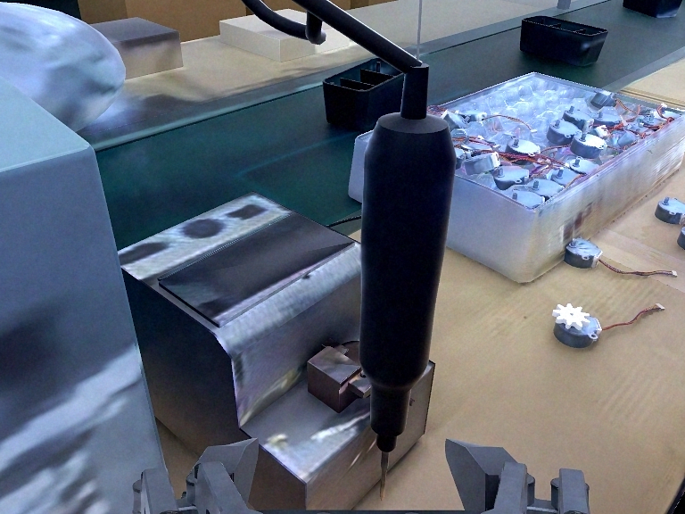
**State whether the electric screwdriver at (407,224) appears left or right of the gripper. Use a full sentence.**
With respect to the fingers, the electric screwdriver at (407,224) is located on the right.

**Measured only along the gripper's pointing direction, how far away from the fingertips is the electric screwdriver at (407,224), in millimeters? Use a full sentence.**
Looking down the gripper's axis, the fingertips are behind the electric screwdriver at (407,224) by 39mm.

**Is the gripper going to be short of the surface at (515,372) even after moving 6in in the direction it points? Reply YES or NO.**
YES

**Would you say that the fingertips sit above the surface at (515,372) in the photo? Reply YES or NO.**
NO.

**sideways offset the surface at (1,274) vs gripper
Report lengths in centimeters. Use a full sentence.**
The arm's lateral step to align the jaws with the surface at (1,274) is 14.6cm left.

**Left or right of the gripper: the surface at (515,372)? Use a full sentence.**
From the hand's current position, the surface at (515,372) is to the right.

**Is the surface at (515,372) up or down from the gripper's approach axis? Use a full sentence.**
In the gripper's frame, the vertical direction toward the surface at (515,372) is down.

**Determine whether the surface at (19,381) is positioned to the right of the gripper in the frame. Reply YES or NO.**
NO

